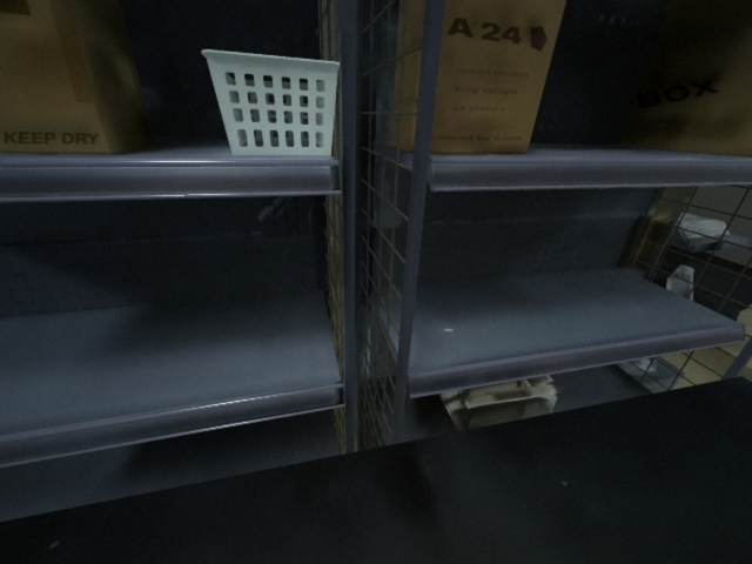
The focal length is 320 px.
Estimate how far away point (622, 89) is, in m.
0.616
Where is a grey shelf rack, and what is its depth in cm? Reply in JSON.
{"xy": [586, 195], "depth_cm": 71.1}
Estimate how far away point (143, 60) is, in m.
0.472
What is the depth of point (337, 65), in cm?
31.3
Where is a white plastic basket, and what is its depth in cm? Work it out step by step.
Location: (283, 67)
Edge pixels: (218, 101), (334, 112)
Apparent size = √((334 - 218)² + (112 - 101)²) = 117 px
Actual size ≈ 11.2 cm
Depth = focal length · actual size / apparent size = 320 · 11.2 / 117 = 30.6 cm
